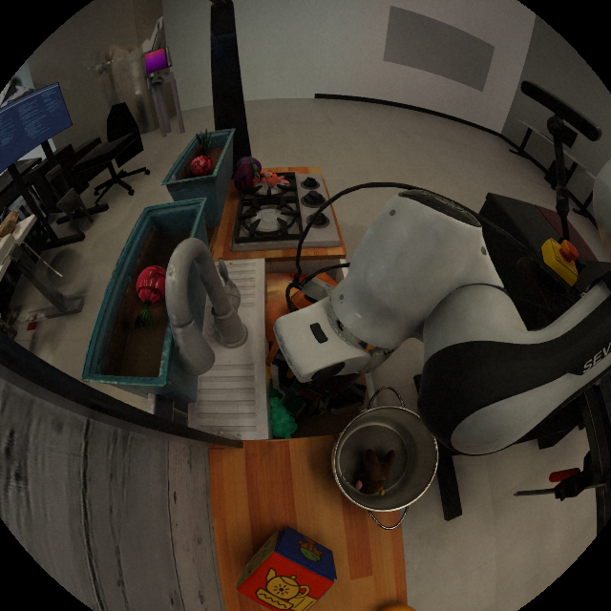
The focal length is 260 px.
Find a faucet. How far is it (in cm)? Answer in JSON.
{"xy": [232, 326], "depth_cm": 34.0}
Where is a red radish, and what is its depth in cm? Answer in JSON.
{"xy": [197, 166], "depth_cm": 41.0}
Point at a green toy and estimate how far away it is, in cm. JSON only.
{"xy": [279, 411], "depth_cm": 38.7}
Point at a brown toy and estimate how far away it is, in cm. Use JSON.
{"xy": [381, 468], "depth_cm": 26.4}
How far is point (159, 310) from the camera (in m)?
0.26
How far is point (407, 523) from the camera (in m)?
0.62
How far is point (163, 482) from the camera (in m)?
0.16
